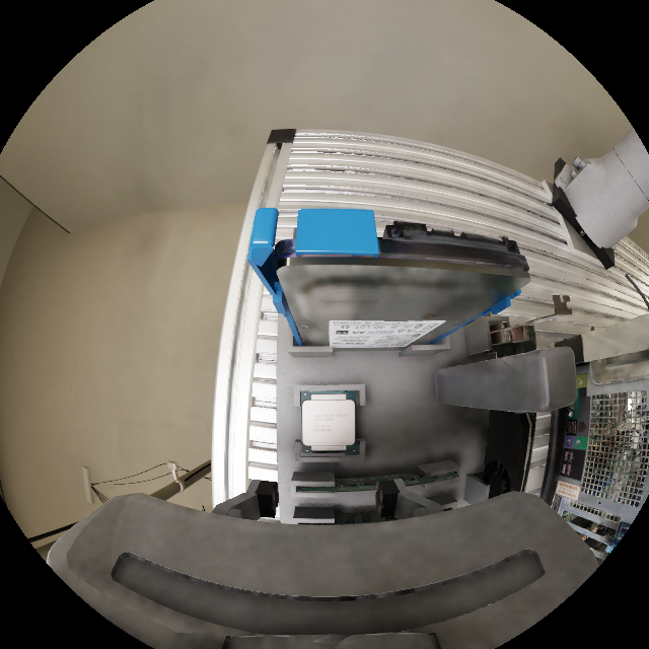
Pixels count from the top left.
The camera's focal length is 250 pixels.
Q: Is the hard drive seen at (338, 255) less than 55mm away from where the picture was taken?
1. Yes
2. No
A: 2. No
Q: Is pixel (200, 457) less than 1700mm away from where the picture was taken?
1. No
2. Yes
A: 2. Yes
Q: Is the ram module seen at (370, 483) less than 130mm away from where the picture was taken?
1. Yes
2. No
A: 2. No
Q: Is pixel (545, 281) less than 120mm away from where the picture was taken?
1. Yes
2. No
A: 2. No
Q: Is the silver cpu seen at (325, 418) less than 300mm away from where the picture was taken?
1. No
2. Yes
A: 2. Yes
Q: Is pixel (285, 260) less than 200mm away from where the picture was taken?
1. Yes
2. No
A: 1. Yes
